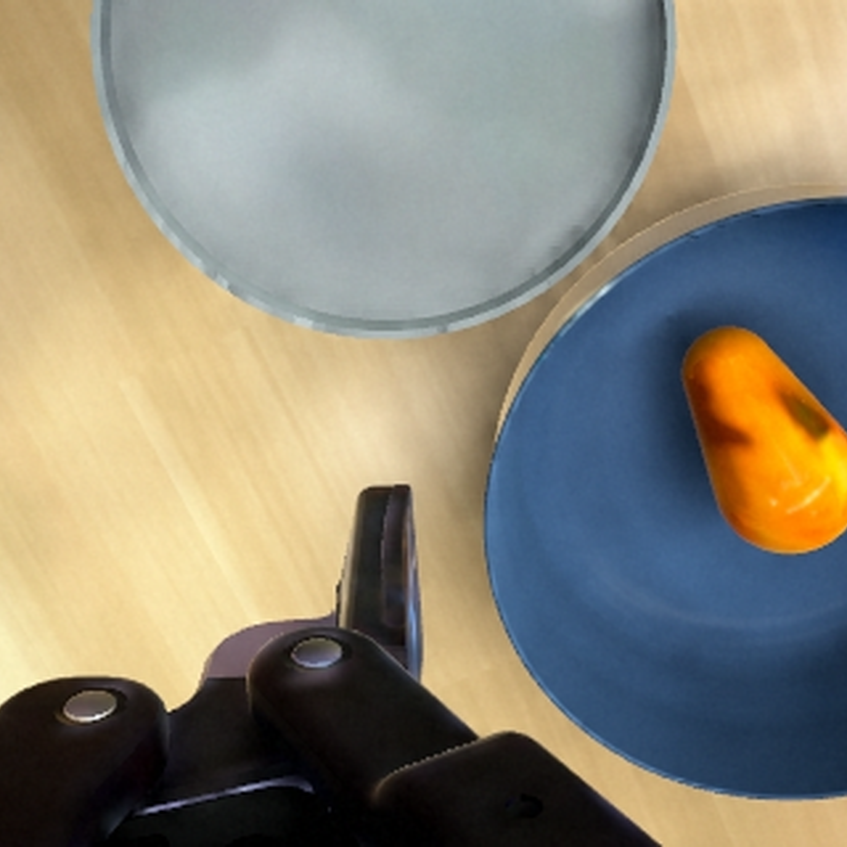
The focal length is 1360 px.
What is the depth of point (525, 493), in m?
0.285
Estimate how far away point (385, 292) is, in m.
0.186
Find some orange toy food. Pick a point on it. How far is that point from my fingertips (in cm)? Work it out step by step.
Where the fingertips would meet: pixel (718, 521), depth ≈ 16.6 cm
Orange toy food: pixel (792, 480), depth ≈ 25.4 cm
Forward = object depth − fingertip depth = 25.4 − 16.6 = 8.8 cm
Right of the fingertips ≈ 3.4 cm
Down from the fingertips ≈ -0.1 cm
Total distance = √(forward² + right² + down²) = √(8.8² + 3.4² + (-0.1)²) = 9.4 cm
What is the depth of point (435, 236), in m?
0.183
